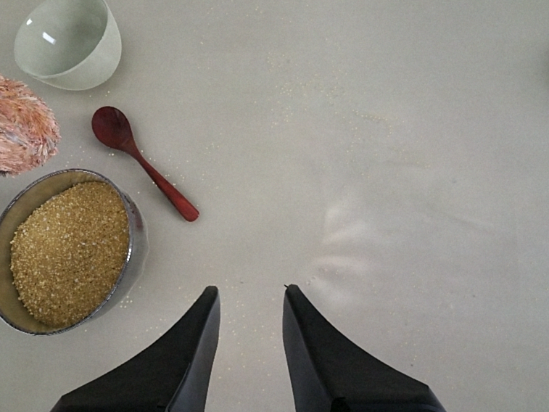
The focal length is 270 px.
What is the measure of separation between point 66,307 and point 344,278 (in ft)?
0.783

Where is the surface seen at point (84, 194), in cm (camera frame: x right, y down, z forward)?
(-18.4, -1.1, 25.8)

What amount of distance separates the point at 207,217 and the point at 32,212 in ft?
0.542

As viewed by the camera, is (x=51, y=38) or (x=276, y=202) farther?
(x=51, y=38)

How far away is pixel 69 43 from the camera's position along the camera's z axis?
350 millimetres

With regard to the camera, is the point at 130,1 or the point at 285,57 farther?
the point at 130,1

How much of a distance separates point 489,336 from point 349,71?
10.95 inches

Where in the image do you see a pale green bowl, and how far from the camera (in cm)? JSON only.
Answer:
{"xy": [76, 22], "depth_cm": 34.3}

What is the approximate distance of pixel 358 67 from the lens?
30.2 cm

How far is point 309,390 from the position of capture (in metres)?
0.072

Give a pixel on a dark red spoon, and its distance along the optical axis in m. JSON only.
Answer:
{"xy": [111, 129], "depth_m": 0.319}

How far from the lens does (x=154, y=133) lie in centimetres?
31.6

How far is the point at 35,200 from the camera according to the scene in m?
0.252

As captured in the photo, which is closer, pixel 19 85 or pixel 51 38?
pixel 19 85

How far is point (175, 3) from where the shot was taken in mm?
365

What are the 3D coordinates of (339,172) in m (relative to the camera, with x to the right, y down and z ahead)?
(0.064, -0.033, 0.275)

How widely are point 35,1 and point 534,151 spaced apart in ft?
2.209

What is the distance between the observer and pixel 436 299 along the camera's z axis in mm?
235

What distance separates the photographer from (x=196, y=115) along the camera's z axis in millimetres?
315
